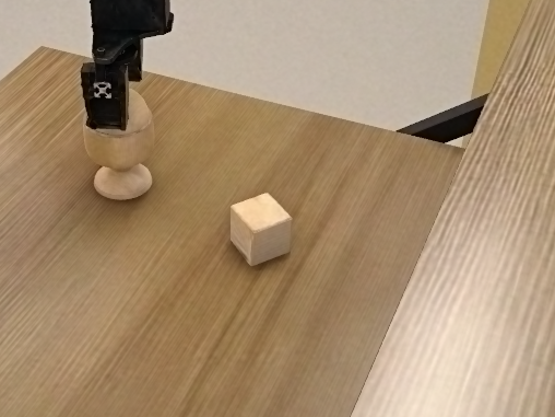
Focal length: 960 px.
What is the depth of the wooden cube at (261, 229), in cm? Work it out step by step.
Actual span ≈ 4.1 cm
Edge pixels: (250, 199), (272, 258)
Span in the image = √((272 - 250)² + (258 - 199)²) = 63 px
Distance = focal length · actual span / span in the image = 960 · 4.1 / 63 = 62.5 cm
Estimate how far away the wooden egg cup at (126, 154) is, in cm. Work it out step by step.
Actual span ≈ 4.2 cm
Edge pixels: (90, 157), (151, 152)
Span in the image = √((151 - 90)² + (157 - 152)²) = 61 px
Distance = focal length · actual span / span in the image = 960 · 4.2 / 61 = 66.1 cm
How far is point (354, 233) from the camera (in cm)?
64.2
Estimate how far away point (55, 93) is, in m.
0.789
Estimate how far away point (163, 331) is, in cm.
57.7
